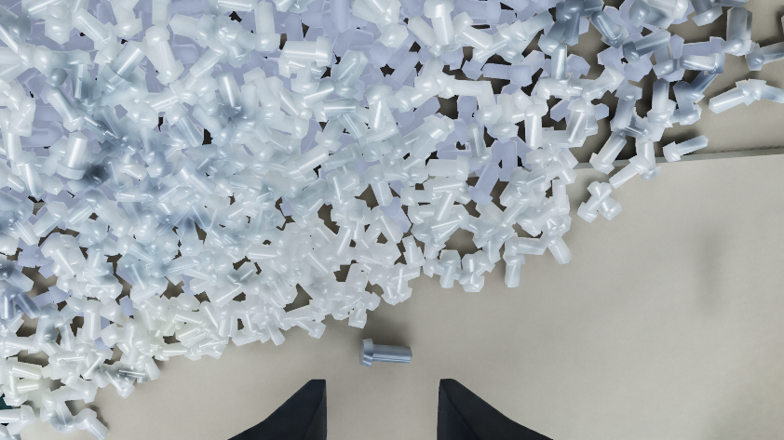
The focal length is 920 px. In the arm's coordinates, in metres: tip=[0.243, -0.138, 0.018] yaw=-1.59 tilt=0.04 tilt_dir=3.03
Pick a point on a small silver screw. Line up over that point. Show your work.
Small silver screw: at (375, 354)
Going straight down, the gripper lands at: (380, 358)
Offset right in the image: about -0.001 m
Offset up in the image: about 0.003 m
Image right, in the arm's axes = (cos(yaw), sin(yaw)) = (cos(-1.59), sin(-1.59)) = (-0.019, -1.000)
Image up, in the arm's axes = (-sin(yaw), cos(yaw)) = (1.000, -0.019)
Move = offset right * image right + offset up * image up = -0.001 * (-0.019, -1.000) + 0.003 * (1.000, -0.019) = (0.003, 0.001) m
New position = tip + move = (0.243, -0.138) + (0.003, 0.001) = (0.246, -0.137) m
Distance to move = sqrt(0.003^2 + 0.001^2) = 0.003 m
Lined up to begin with (within 0.02 m)? 0.003 < 0.02, so yes
